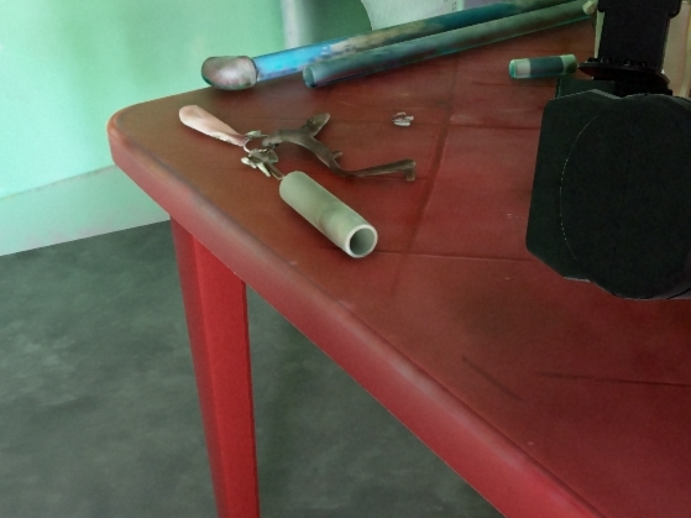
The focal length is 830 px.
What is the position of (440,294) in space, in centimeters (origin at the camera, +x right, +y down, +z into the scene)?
(5.9, 2.2, 51.4)

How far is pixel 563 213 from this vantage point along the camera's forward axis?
0.32 meters

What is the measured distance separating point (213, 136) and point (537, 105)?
1.029ft

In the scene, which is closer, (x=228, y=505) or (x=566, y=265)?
(x=566, y=265)

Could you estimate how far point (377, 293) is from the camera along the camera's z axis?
0.52 m

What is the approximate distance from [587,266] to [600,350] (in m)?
0.16

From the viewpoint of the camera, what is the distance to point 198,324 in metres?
0.92

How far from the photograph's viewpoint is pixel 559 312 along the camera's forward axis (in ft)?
1.61

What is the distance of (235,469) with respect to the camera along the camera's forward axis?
1030 millimetres

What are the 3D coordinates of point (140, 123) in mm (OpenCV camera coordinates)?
(-200, -133, 813)

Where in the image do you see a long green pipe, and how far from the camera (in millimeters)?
(408,51), 922 millimeters

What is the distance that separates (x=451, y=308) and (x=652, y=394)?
128mm

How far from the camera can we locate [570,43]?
984mm

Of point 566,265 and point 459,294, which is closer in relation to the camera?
point 566,265

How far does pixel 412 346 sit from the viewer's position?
1.536ft

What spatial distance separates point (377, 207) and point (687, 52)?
1.163ft

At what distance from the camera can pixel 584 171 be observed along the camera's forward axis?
1.018 feet

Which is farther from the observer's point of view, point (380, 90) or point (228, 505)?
point (228, 505)

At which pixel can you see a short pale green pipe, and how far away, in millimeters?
(308, 205), 589 millimeters
